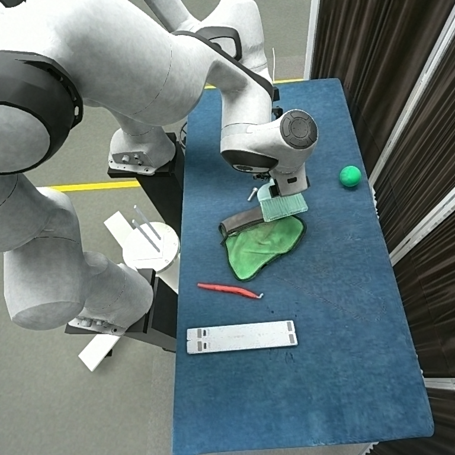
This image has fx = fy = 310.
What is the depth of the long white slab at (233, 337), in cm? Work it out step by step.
Physical size ≈ 27.3 cm
Opposite edges: (187, 341), (294, 332)
Size in pixels = sqrt((294 - 187)^2 + (341 - 332)^2) = 107 px
Distance from the camera = focal length * physical size / size in pixels = 310 * 27.3 / 107 = 79.1 cm
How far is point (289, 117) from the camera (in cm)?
52.1
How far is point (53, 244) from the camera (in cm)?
48.7
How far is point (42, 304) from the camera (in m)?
0.443
